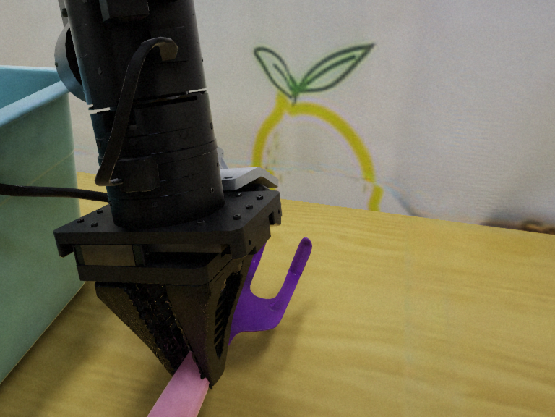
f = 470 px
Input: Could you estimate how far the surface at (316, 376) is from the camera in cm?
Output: 32.2 cm
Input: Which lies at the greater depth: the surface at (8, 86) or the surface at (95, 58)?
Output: The surface at (8, 86)
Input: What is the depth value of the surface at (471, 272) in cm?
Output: 42.7 cm
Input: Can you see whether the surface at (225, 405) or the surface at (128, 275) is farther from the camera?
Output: The surface at (225, 405)
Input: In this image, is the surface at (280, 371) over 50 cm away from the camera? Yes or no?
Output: No
